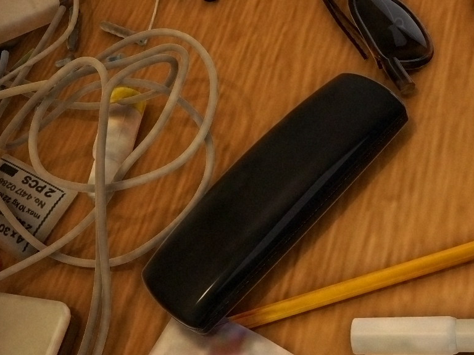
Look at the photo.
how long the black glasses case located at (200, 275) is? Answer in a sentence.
It's about 15.5 cm long.
